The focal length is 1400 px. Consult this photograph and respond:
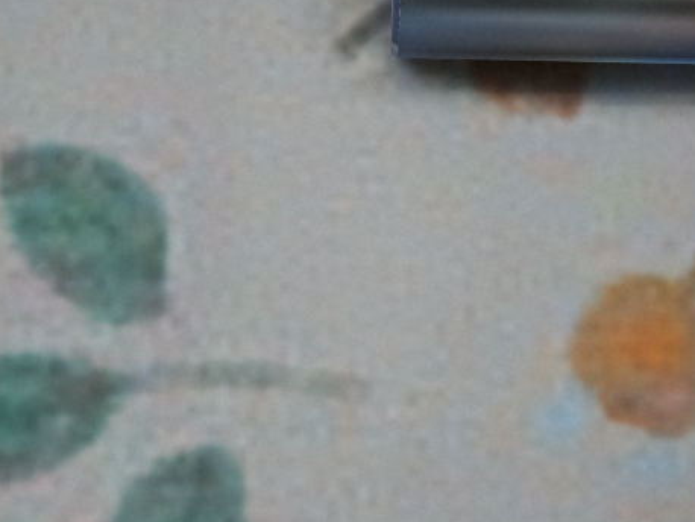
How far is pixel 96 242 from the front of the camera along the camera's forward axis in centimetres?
21.7

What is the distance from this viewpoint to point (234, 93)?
0.225 metres

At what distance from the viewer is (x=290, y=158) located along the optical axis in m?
0.222

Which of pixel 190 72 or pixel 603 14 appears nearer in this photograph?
pixel 603 14

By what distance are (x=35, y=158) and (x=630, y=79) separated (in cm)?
9.6

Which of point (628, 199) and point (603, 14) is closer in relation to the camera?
point (603, 14)

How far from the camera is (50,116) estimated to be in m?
0.223

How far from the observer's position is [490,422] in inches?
8.30

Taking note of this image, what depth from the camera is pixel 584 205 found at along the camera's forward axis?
22.2cm

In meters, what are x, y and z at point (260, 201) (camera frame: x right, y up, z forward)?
(-0.014, 0.009, 0.220)

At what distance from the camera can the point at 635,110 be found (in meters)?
0.227

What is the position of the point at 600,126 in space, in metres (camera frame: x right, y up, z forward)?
(0.041, 0.022, 0.226)

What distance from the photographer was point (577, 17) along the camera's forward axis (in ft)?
0.662

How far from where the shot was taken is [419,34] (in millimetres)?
212

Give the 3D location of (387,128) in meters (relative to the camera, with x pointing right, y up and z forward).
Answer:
(0.006, 0.021, 0.224)

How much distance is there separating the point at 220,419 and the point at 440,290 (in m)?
0.039

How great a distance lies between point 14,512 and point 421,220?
7.6cm

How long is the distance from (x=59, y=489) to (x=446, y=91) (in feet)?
0.286

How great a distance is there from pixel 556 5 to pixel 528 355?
2.10 inches

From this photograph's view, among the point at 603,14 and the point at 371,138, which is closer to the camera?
the point at 603,14

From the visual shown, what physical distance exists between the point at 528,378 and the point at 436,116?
0.147 feet
